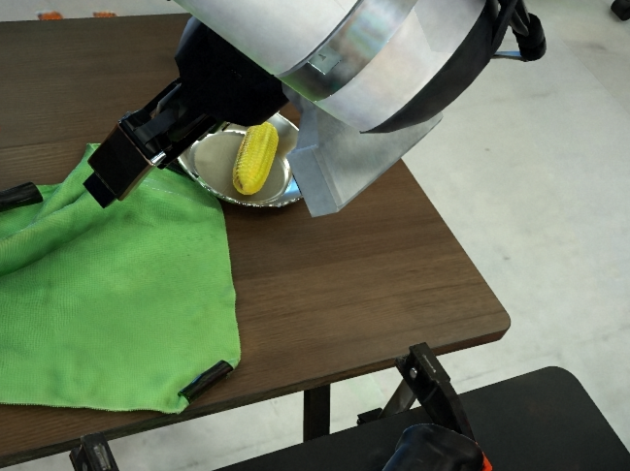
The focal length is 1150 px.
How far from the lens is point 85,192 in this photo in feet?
3.047

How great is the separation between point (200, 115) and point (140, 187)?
32.2 centimetres

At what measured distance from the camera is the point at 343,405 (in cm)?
182.0

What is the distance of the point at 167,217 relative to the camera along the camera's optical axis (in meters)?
0.977

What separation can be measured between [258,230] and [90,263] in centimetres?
16.0

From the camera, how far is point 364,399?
1.843 metres

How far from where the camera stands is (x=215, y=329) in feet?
3.009

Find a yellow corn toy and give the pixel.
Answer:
[255,149]

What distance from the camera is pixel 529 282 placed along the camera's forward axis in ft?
7.113

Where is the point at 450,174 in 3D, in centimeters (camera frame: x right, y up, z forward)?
(27.3, 12.2, 231.0)

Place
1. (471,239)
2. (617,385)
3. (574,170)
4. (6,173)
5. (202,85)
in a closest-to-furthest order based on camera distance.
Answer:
(202,85) < (6,173) < (617,385) < (471,239) < (574,170)

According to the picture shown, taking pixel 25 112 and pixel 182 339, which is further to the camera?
pixel 25 112

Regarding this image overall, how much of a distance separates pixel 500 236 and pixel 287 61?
1788mm

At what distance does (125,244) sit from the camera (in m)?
0.946

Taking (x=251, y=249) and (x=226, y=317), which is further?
(x=251, y=249)

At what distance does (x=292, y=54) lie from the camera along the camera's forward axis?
47.8cm

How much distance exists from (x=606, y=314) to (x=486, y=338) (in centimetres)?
122.8

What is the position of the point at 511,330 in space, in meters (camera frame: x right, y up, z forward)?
(0.351, -0.171, 2.062)
